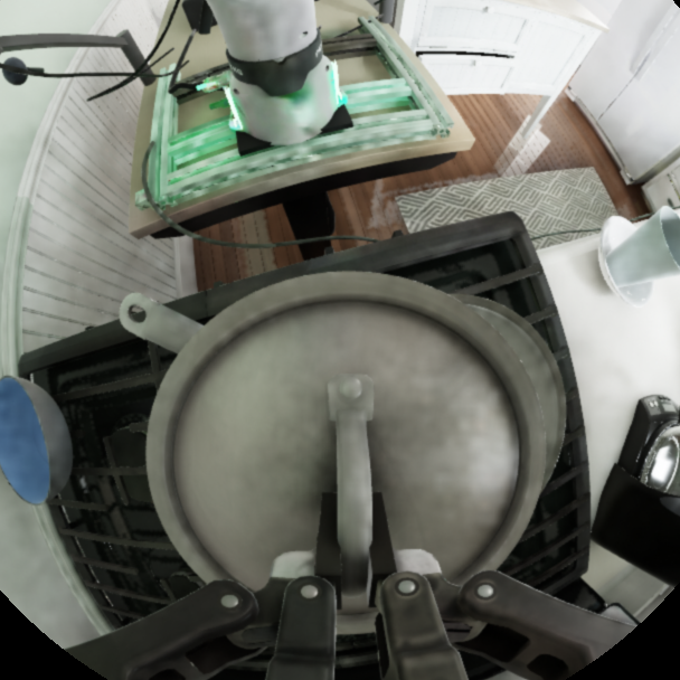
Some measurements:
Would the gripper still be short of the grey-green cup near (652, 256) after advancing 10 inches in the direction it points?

no

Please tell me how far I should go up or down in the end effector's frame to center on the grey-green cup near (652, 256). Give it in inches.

4.5 inches up

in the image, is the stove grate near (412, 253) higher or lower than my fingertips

higher

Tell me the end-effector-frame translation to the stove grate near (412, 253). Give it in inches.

2.8 inches right, 4.1 inches up and 8.7 inches forward

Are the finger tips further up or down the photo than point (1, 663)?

up

